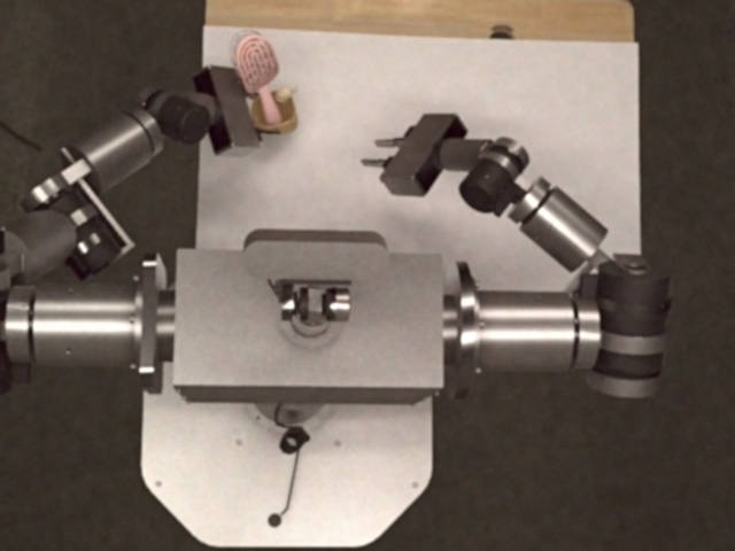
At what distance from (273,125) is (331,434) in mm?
655

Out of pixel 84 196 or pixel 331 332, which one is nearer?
pixel 331 332

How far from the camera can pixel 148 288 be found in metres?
1.521

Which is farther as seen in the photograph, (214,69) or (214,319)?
(214,69)

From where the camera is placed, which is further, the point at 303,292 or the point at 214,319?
the point at 214,319

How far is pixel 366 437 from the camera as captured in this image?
2552 millimetres

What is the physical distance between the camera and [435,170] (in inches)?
80.20

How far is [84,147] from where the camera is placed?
1856 millimetres

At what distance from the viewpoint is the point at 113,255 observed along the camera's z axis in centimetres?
183.0

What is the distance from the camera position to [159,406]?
2.528m

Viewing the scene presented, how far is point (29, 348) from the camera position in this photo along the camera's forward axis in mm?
1553

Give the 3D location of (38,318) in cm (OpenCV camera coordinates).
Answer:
(-39.3, 5.1, 153.4)

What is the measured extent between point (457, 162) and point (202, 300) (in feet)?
2.030

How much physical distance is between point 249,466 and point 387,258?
125.2 cm

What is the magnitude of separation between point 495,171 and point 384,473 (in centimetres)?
86.8

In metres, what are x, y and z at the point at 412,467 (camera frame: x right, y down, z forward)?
(0.090, 0.382, 2.551)

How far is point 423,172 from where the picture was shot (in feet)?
6.618
